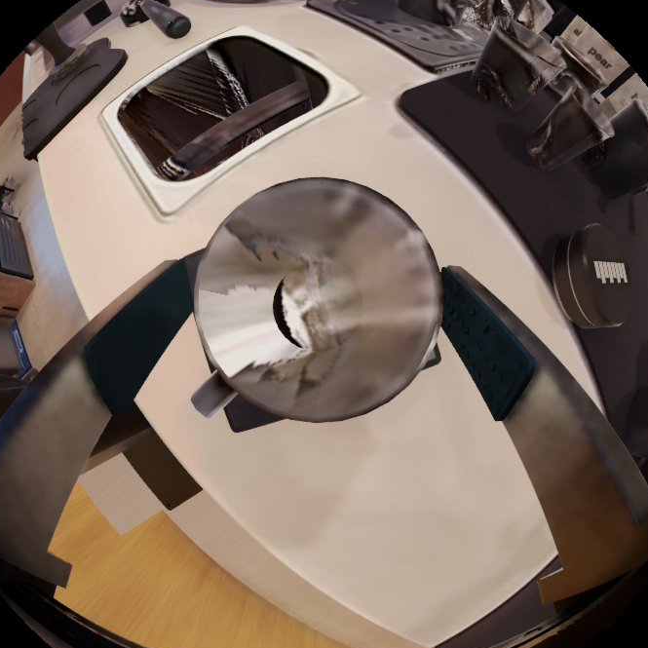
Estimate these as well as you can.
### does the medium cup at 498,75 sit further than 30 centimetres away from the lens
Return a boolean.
False

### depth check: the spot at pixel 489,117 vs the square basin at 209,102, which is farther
square basin at 209,102

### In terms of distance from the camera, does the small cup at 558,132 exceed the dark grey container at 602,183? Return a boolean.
False

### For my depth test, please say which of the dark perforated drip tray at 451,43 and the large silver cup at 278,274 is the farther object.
dark perforated drip tray

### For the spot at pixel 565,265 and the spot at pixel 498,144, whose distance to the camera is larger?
spot at pixel 498,144

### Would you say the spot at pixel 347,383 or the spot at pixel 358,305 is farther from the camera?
spot at pixel 358,305

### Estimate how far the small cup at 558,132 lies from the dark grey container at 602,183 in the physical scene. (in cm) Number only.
10.2

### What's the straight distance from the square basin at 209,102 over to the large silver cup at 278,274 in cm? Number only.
26.7

